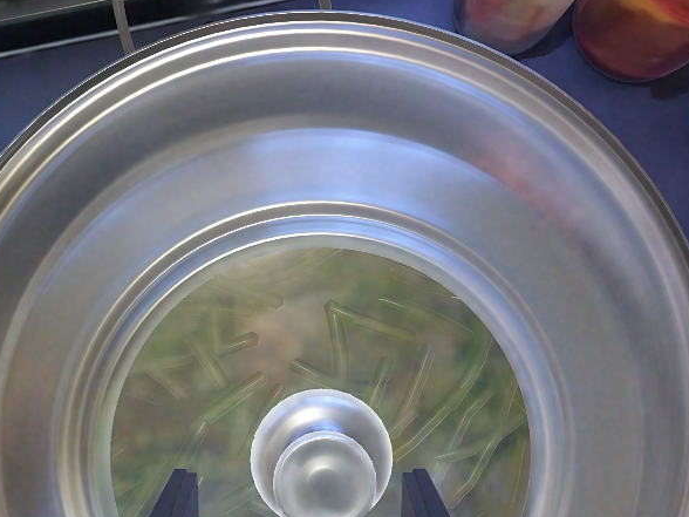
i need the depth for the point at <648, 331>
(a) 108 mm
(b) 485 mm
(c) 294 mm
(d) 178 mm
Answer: c
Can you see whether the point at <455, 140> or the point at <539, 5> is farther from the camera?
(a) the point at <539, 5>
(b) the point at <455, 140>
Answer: a
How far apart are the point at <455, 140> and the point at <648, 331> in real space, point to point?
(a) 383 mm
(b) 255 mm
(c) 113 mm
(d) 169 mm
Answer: c
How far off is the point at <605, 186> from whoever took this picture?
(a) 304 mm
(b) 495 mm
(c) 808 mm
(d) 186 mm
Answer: a
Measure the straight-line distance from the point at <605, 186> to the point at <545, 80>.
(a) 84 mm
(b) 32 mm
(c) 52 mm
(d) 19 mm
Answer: c
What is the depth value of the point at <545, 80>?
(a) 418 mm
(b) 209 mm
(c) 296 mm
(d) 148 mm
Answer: c
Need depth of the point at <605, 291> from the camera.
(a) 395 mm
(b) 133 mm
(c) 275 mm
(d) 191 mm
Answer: c
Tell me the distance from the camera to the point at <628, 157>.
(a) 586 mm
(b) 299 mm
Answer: b
